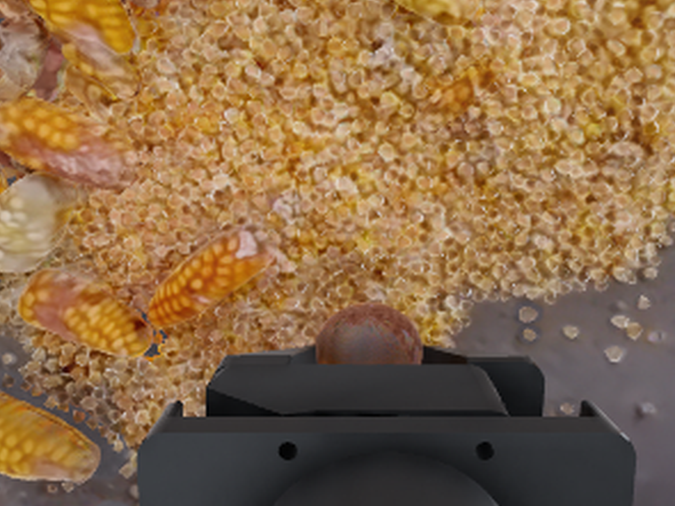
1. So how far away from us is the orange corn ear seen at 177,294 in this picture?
270 millimetres.
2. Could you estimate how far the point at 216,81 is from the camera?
254 millimetres.
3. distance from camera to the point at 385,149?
262 millimetres.
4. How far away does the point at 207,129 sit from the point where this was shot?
261 millimetres.
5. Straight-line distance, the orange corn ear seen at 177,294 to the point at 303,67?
133 millimetres.
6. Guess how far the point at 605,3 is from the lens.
231 millimetres.
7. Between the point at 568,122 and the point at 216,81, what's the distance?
183 millimetres.
